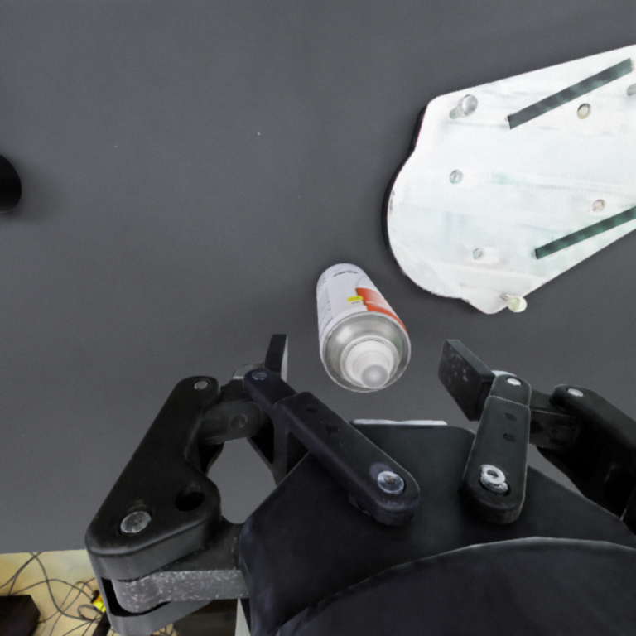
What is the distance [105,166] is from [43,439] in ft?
1.033

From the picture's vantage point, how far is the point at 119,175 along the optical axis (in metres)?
0.276

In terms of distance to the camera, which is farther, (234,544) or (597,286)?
(597,286)

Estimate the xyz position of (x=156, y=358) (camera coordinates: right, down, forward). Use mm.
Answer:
(-169, 42, 336)

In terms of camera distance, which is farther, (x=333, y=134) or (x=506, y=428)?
(x=333, y=134)

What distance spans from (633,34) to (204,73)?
0.335 m

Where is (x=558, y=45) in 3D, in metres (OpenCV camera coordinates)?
(0.188, -0.213, 0.251)

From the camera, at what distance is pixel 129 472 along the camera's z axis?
0.072m

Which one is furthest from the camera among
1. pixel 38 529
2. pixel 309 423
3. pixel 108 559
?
pixel 38 529

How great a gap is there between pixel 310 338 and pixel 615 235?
28.8 cm

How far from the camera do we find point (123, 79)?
0.253 meters

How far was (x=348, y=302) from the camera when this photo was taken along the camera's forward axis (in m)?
0.191

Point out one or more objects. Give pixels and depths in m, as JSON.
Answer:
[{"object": "white plate", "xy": [542, 180], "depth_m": 0.264}]

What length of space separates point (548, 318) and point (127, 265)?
0.420 m

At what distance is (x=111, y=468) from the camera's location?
385 mm

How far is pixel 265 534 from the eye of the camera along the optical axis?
6.4 centimetres

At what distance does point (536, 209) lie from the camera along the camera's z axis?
27.1 centimetres

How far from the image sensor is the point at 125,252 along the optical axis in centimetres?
29.9
